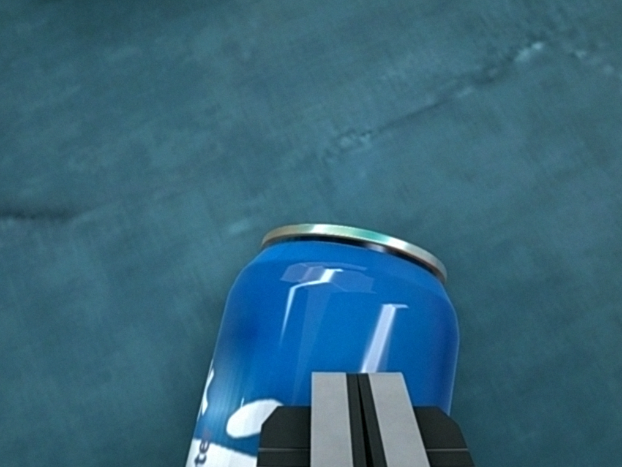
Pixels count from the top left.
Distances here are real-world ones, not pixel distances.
From pixel (368, 338) to pixel (292, 313) it is 2 centimetres.
Measured in 3D, the distance from pixel (360, 333) to pixel (402, 406) is 7 centimetres.
In this image, the depth of pixel (368, 338) is roughly 16 centimetres.
The straight-line distance between pixel (379, 345) and pixel (258, 297) is 3 centimetres.
In this image, the depth of pixel (379, 345) is roughly 17 centimetres.
